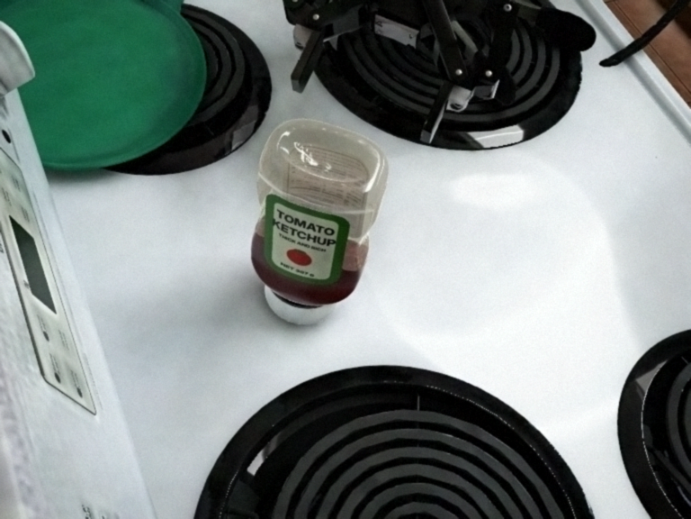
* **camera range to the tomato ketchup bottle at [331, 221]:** 528 mm
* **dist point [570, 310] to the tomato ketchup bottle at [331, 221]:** 225 mm
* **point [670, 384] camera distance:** 650 mm
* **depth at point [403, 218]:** 691 mm
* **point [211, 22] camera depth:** 760 mm
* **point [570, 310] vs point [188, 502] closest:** Point [188, 502]
